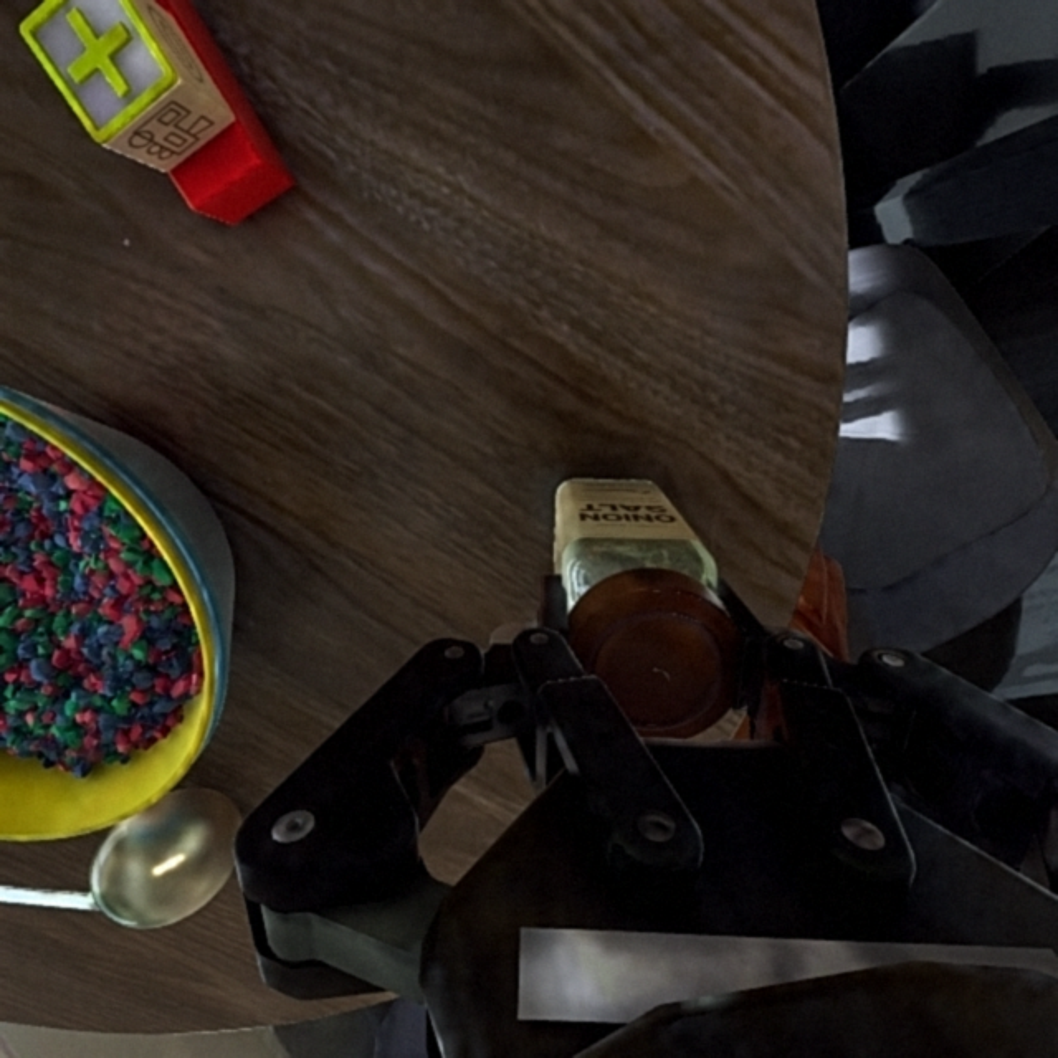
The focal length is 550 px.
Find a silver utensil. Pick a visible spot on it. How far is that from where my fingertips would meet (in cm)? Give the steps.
Where the fingertips would meet: pixel (629, 600), depth ≈ 17.0 cm
Silver utensil: pixel (157, 876), depth ≈ 25.4 cm
Ahead = object depth - fingertip depth = 25.4 - 17.0 = 8.4 cm
Right of the fingertips ≈ -20.2 cm
Down from the fingertips ≈ 13.8 cm
Straight-line distance = √(ahead² + right² + down²) = √(8.4² + (-20.2)² + 13.8²) = 25.9 cm
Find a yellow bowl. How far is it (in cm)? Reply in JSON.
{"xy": [124, 794], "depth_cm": 21.1}
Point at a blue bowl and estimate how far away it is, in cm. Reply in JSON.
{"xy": [179, 496], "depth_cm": 19.7}
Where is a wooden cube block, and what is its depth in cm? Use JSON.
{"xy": [156, 81], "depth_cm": 14.3}
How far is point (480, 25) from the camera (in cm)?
18.4
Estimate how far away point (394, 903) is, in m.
0.073
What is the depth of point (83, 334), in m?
0.218
